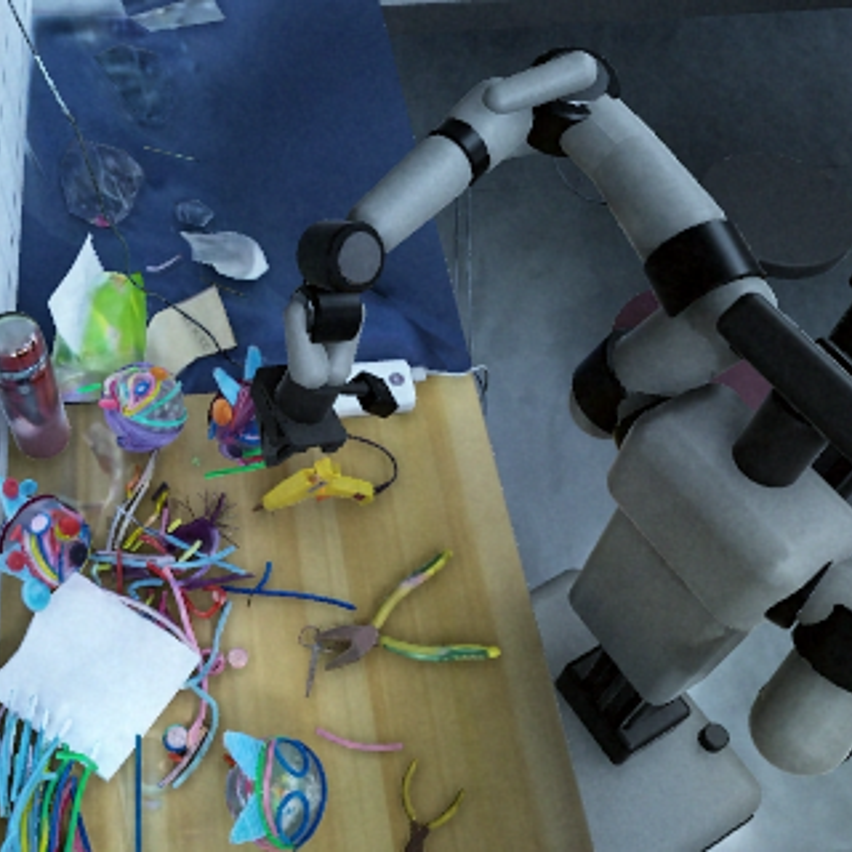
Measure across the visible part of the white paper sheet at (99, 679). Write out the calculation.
Physical size ≈ 17.0 cm
Opposite edges: (29, 628), (154, 719)
Apparent size = √((154 − 29)² + (719 − 628)²) = 155 px
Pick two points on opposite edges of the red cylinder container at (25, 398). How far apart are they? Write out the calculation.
Physical size ≈ 6.5 cm
Opposite edges: (8, 420), (60, 400)
Apparent size = √((60 − 8)² + (420 − 400)²) = 56 px
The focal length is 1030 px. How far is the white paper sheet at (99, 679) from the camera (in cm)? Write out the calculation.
Depth = focal length × physical size / apparent size = 1030 × 17.0 / 155 = 113.0 cm
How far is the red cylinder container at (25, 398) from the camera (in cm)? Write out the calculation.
Depth = focal length × physical size / apparent size = 1030 × 6.5 / 56 = 119.6 cm
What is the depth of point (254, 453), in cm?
122.0
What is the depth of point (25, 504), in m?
1.144
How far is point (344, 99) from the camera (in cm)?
167.7
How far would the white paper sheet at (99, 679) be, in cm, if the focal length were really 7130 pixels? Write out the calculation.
Depth = focal length × physical size / apparent size = 7130 × 17.0 / 155 = 782.0 cm
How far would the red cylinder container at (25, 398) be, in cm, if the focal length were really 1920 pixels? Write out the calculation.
Depth = focal length × physical size / apparent size = 1920 × 6.5 / 56 = 222.9 cm
